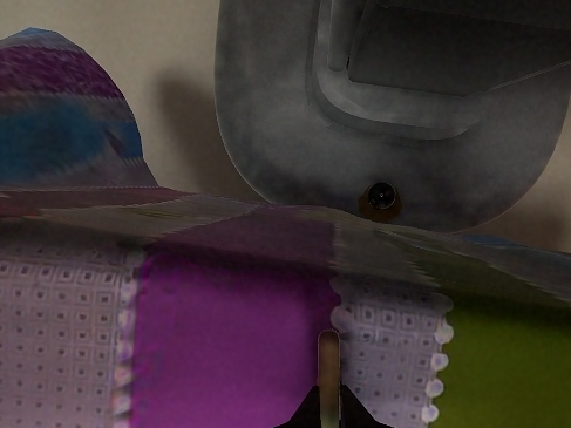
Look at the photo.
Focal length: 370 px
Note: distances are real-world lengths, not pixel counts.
Compute the norm of the vector from the point at (415, 218) to the point at (473, 272). No need to be exact. Spell it out.

forty-one centimetres

How far does the point at (90, 354) lie from the point of view of this shot? No need to be exact. Spell it out.

twelve centimetres

Next: the point at (182, 375) or the point at (415, 218), which is closer to the camera?

the point at (182, 375)

depth of the point at (473, 272)
No need to be exact. Spell it out.

fifteen centimetres

Could you tell me how far apart the point at (182, 375) and the point at (165, 277) really are? No need to be exact. Spell it out.

three centimetres

